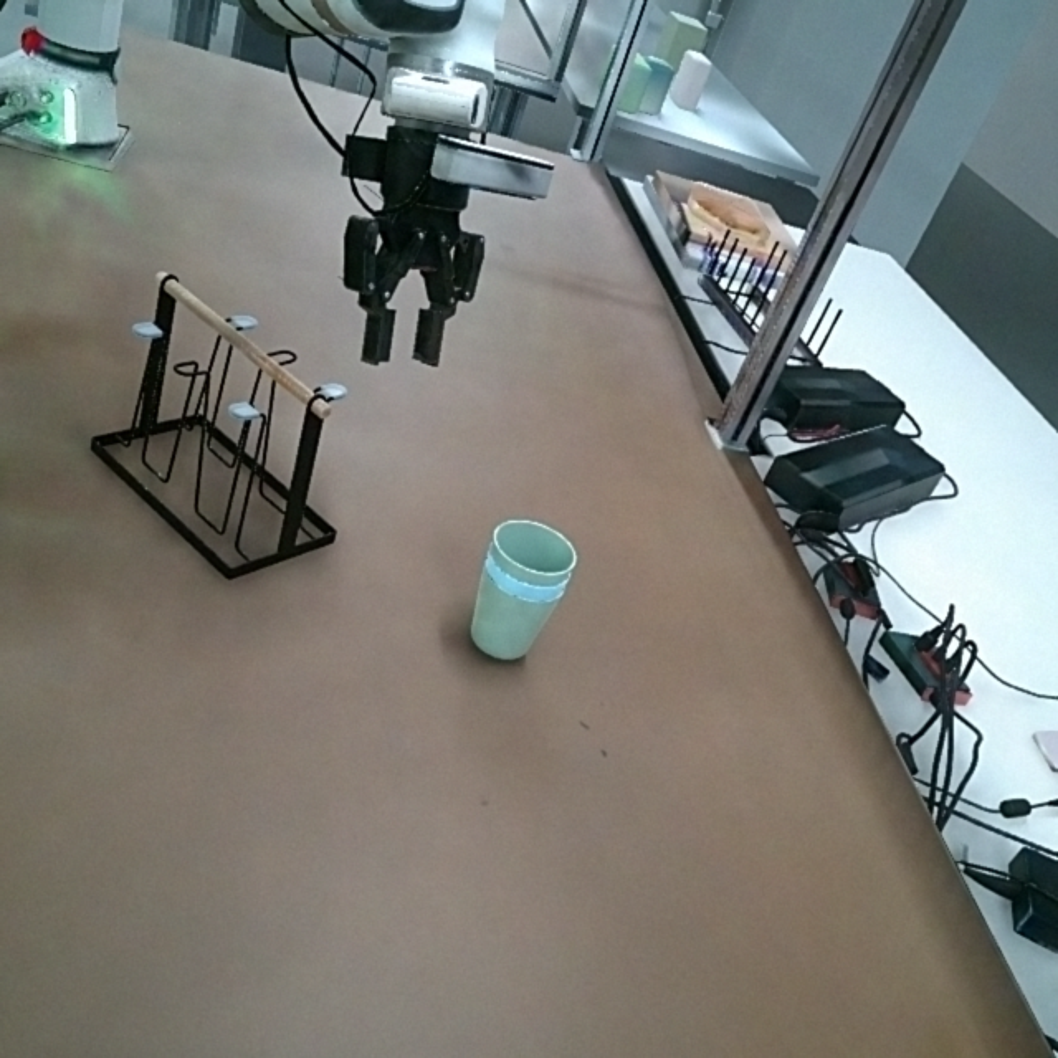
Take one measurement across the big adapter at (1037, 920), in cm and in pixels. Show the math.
True span ≈ 4.1 cm
Edges: (1028, 940), (1049, 897)
Span in the image = √((1049 - 1028)² + (940 - 897)²) = 48 px
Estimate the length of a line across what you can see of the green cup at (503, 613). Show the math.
True span ≈ 6.3 cm
Edges: (476, 604), (541, 626)
Span in the image = √((541 - 476)² + (626 - 604)²) = 69 px
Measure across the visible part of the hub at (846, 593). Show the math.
True span ≈ 5.6 cm
Edges: (828, 598), (875, 587)
Span in the image = √((875 - 828)² + (598 - 587)²) = 48 px
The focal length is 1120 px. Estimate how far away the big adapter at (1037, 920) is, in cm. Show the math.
Distance from the camera = focal length · true span / span in the image = 1120 · 4.1 / 48 = 95.7 cm
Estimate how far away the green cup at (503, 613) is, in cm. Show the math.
Distance from the camera = focal length · true span / span in the image = 1120 · 6.3 / 69 = 102.3 cm
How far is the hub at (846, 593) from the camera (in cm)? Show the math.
Distance from the camera = focal length · true span / span in the image = 1120 · 5.6 / 48 = 130.7 cm
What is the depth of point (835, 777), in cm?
105.5
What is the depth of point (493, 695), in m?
1.00
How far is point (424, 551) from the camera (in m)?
1.14
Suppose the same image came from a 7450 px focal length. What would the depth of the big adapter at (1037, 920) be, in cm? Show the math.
Distance from the camera = focal length · true span / span in the image = 7450 · 4.1 / 48 = 636.4 cm
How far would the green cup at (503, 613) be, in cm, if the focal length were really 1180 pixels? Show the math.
Distance from the camera = focal length · true span / span in the image = 1180 · 6.3 / 69 = 107.7 cm
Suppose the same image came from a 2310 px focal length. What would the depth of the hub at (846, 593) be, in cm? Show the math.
Distance from the camera = focal length · true span / span in the image = 2310 · 5.6 / 48 = 269.5 cm
